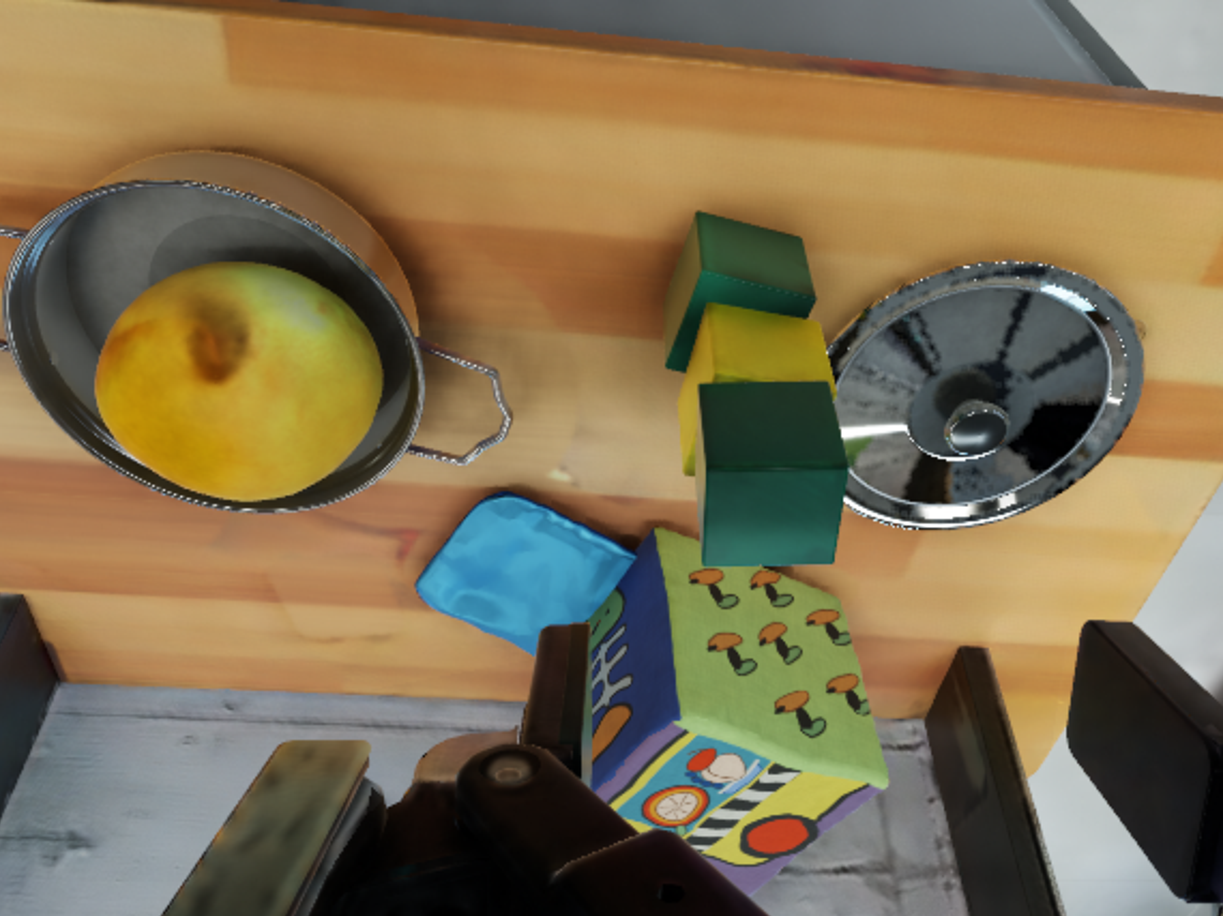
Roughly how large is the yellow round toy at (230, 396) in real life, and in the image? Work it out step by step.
Actual span: about 5.7 cm
Edge pixels: (185, 488), (293, 272)
Span in pixels = sqrt((293 - 185)^2 + (488 - 272)^2) = 241 px
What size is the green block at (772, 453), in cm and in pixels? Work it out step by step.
Actual span: about 4.0 cm
Edge pixels: (772, 381), (772, 565)
Span in pixels = 565 - 381 = 184 px
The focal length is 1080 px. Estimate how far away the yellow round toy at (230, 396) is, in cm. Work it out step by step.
Distance = focal length * actual span / span in pixels = 1080 * 5.7 / 241 = 25.5 cm
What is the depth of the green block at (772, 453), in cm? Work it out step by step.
Distance = focal length * actual span / span in pixels = 1080 * 4.0 / 184 = 23.5 cm
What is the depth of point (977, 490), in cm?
34.0
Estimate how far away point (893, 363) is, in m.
0.30
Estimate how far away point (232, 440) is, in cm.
24.5
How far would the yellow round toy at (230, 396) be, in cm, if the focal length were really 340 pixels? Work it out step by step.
Distance = focal length * actual span / span in pixels = 340 * 5.7 / 241 = 8.0 cm
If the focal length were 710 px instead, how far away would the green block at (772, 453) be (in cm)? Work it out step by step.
Distance = focal length * actual span / span in pixels = 710 * 4.0 / 184 = 15.4 cm
